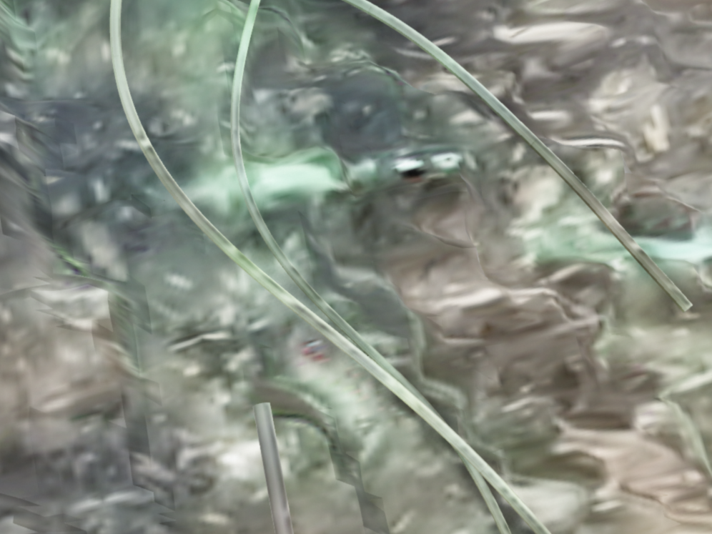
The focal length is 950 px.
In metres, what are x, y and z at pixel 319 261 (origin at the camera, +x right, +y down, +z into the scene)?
(-0.012, -0.002, 0.312)

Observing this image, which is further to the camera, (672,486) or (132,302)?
(132,302)

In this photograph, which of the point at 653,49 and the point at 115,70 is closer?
the point at 115,70

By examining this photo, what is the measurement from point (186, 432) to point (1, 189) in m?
0.098

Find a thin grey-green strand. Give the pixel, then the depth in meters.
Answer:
(344, 327), 0.305 meters

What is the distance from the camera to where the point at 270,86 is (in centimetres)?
34.2

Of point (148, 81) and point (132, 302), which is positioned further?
point (148, 81)

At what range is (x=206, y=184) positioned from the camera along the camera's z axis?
1.062 ft

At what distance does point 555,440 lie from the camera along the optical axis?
11.84 inches

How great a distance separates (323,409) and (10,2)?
0.193 metres

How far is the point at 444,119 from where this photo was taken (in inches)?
13.22

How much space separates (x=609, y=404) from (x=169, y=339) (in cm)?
14.6

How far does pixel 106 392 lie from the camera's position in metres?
0.298

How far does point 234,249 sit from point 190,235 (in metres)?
0.029

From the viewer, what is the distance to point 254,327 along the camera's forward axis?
0.316m

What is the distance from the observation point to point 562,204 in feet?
1.072

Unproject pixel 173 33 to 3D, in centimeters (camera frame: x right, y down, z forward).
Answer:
(-6.5, -8.4, 33.9)

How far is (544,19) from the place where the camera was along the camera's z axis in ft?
1.146
